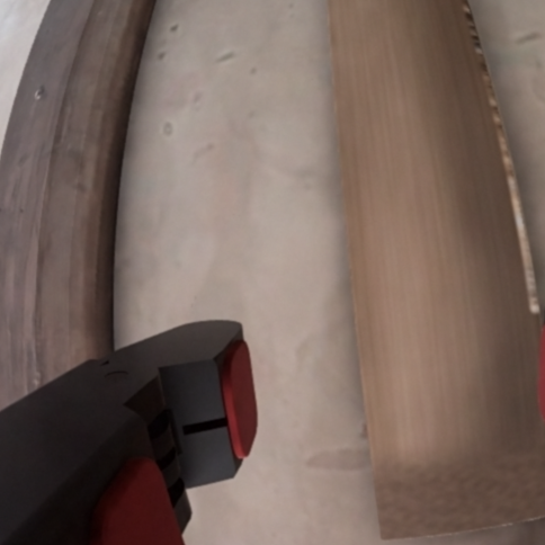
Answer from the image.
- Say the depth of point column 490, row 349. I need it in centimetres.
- 18.7 cm
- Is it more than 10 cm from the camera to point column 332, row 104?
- yes
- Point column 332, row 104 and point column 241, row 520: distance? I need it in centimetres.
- 27.5 cm
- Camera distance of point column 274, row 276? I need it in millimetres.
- 254 mm
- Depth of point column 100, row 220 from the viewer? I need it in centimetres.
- 28.0 cm
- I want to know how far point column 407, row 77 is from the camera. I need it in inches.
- 8.6 in
